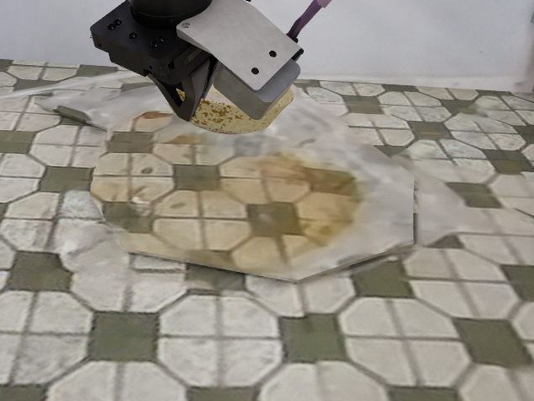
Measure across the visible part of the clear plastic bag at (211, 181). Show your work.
Physical size ≈ 28.9 cm
Edges: (92, 179), (414, 185)
Size in the image = √((414 - 92)² + (185 - 179)²) = 322 px
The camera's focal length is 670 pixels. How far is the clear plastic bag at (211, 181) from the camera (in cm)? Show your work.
Depth = focal length × physical size / size in the image = 670 × 28.9 / 322 = 60.1 cm
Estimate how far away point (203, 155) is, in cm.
62.0
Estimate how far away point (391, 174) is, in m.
0.63
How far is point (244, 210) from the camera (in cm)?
54.7
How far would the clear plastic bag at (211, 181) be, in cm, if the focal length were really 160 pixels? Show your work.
Depth = focal length × physical size / size in the image = 160 × 28.9 / 322 = 14.4 cm
